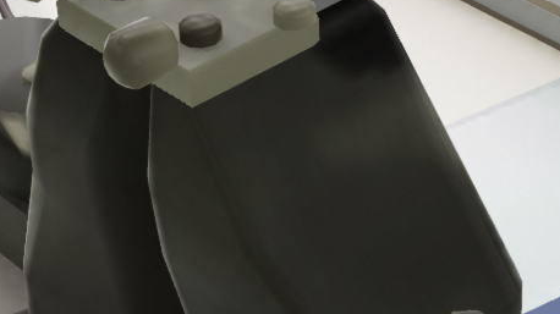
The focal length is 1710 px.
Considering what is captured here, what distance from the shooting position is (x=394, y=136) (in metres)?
0.27

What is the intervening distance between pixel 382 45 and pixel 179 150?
1.53 inches

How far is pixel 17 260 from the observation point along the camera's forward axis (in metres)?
0.35

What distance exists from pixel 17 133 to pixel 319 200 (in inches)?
3.49

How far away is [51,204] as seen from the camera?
309mm

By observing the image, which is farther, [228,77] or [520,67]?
[520,67]

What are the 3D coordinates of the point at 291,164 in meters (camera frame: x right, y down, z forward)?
(0.002, 0.001, 0.264)

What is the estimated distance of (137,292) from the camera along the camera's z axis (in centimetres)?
30.1

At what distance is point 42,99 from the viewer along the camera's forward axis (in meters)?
0.29

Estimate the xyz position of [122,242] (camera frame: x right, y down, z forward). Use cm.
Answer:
(-2.7, 1.5, 29.7)

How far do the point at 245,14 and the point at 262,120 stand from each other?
0.02 m

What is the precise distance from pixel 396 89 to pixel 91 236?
0.207 ft

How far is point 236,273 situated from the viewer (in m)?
0.26

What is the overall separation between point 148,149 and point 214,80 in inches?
1.20

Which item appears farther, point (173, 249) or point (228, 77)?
point (173, 249)

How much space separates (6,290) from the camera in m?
0.36

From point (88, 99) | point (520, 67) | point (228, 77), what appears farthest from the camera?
point (520, 67)

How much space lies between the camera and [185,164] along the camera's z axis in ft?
0.87

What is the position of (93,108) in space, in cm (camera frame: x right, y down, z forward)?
(-3.0, -0.8, 27.7)

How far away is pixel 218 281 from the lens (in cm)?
27.0

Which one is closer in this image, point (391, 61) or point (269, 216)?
point (269, 216)

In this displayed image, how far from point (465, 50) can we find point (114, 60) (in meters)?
0.24

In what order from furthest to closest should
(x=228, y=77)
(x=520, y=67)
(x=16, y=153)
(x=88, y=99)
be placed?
(x=520, y=67) → (x=16, y=153) → (x=88, y=99) → (x=228, y=77)
